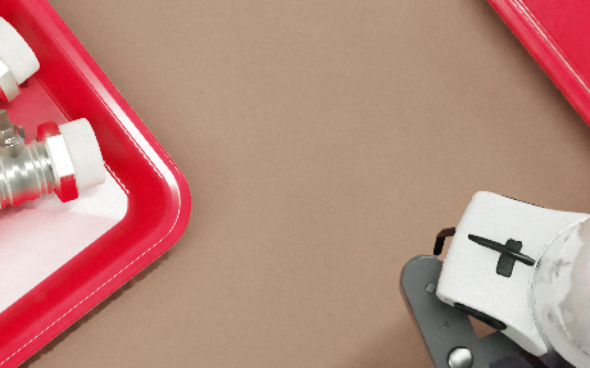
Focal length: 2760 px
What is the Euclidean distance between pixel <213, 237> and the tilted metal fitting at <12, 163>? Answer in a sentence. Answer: The 3D distance between pixel <213, 237> and the tilted metal fitting at <12, 163> comes to 14 cm.
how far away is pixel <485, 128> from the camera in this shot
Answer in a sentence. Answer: Pixel <485, 128> is at a depth of 175 cm.
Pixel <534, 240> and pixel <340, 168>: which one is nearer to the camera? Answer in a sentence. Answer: Of pixel <534, 240> and pixel <340, 168>, the shallower in depth is pixel <534, 240>.
